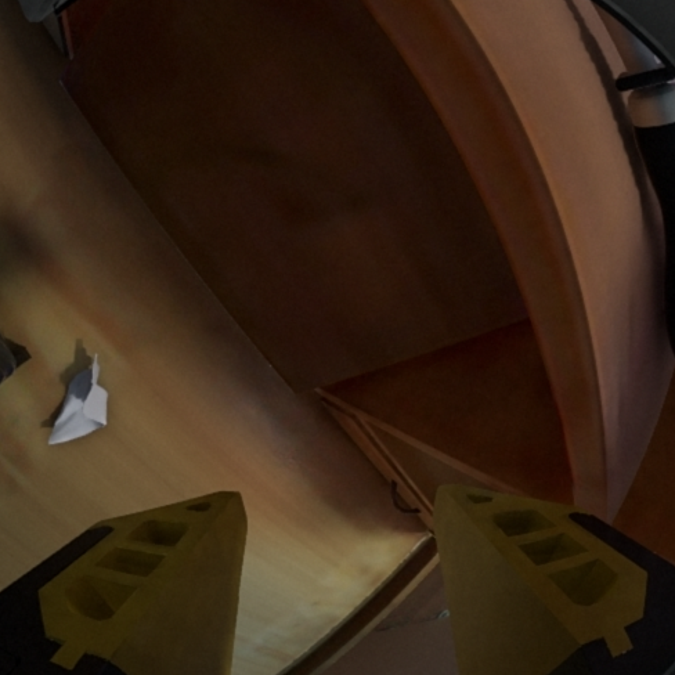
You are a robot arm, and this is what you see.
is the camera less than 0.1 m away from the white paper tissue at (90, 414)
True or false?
false

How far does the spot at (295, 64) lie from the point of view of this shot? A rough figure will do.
17 cm

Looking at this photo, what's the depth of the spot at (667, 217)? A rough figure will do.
8 cm

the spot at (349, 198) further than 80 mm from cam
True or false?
true

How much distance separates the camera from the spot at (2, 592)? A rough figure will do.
3 cm

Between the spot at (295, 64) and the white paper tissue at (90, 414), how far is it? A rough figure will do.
25 cm

